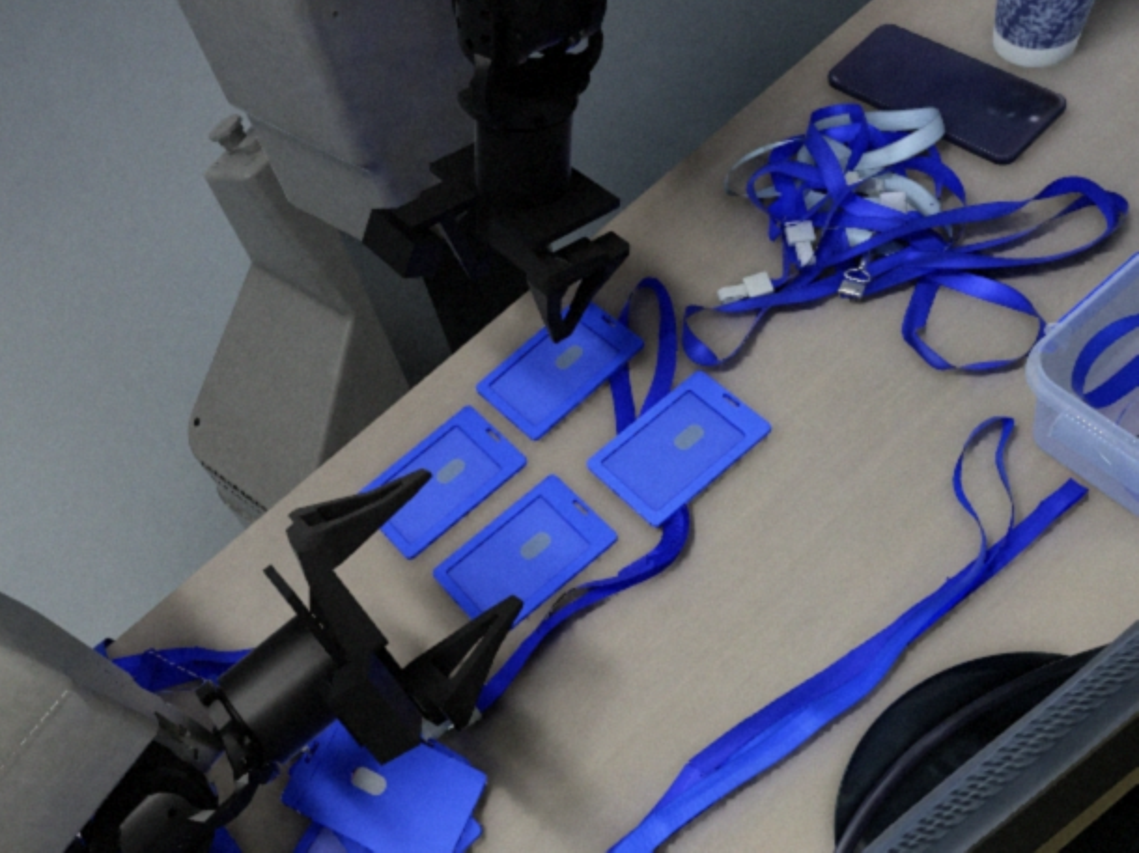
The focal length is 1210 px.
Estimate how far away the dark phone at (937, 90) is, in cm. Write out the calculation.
Physical size ≈ 16.3 cm
Endpoints: (849, 52), (1041, 135)
Size in the image = √((1041 − 849)² + (135 − 52)²) = 209 px
Distance = focal length × physical size / size in the image = 1210 × 16.3 / 209 = 94.4 cm
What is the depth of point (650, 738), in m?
0.72
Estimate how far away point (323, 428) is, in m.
1.32
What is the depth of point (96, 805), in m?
0.57
